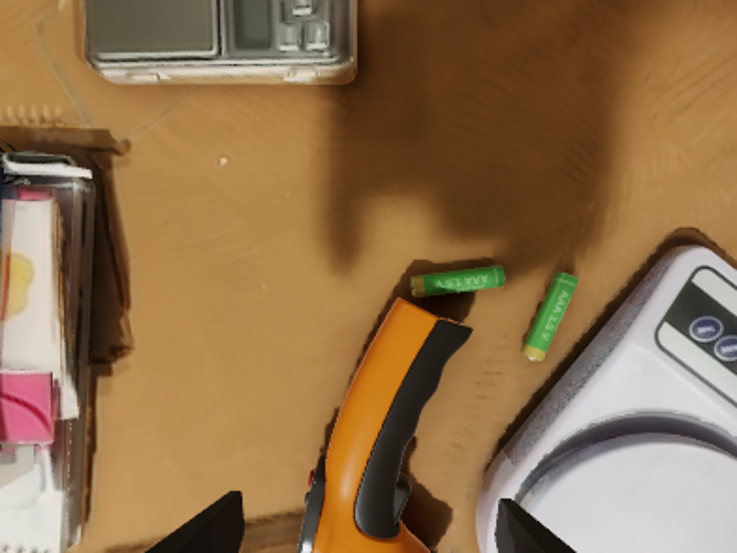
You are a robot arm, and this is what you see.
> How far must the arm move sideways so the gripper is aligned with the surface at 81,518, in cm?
16.1 cm left
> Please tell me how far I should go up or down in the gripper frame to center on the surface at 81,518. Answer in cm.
8.3 cm down
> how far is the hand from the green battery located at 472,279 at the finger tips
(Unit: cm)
10.8 cm
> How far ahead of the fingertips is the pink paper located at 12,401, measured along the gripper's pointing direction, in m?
0.054 m
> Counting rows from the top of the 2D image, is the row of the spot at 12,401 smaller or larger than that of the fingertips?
Smaller
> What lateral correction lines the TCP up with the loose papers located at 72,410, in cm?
13.2 cm left
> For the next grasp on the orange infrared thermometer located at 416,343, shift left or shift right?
Right
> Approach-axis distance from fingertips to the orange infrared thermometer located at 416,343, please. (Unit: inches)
2.4 in
